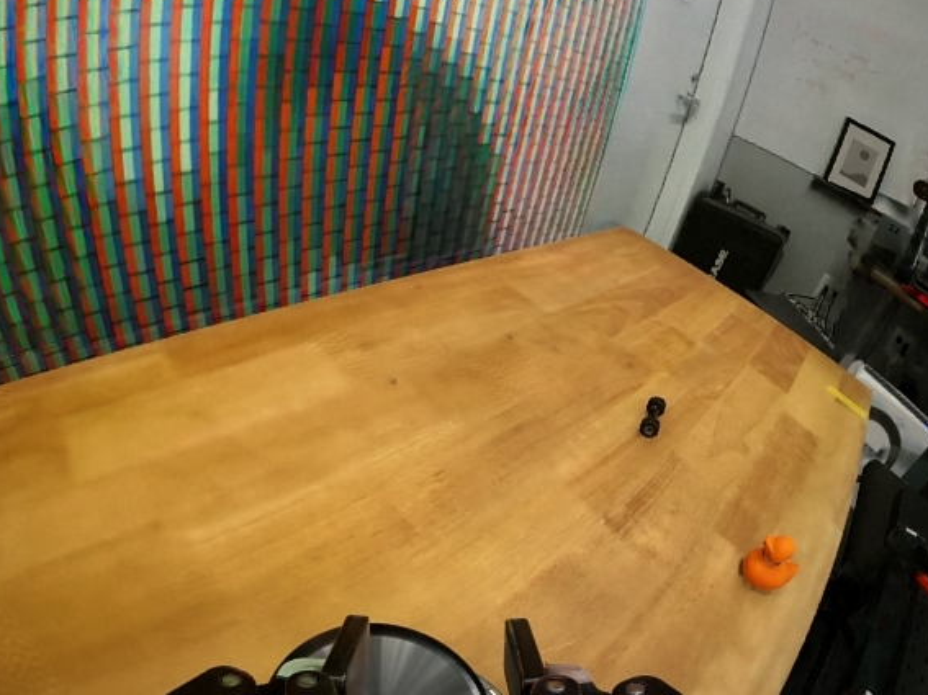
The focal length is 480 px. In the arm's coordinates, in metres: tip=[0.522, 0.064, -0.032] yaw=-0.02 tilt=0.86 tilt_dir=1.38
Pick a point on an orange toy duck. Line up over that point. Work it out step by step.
Orange toy duck: at (763, 573)
Spot straight below the gripper: (420, 666)
Error right in the picture ~ 0.296 m
Error up in the picture ~ 0.077 m
Picture right, in the arm's axes = (cos(yaw), sin(yaw)) = (cos(-0.02), sin(-0.02)) = (1.000, -0.020)
Picture up, in the arm's axes = (-sin(yaw), cos(yaw)) = (0.020, 1.000)
Move = error right * picture right + error up * picture up = 0.296 * (1.000, -0.020) + 0.077 * (0.020, 1.000) = (0.298, 0.071) m
Goal = tip + move = (0.522, 0.064) + (0.298, 0.071) = (0.820, 0.135) m
Length of the move = sqrt(0.298**2 + 0.071**2) = 0.306 m
Lined up already (within 0.02 m)? 0.306 >= 0.02, so no
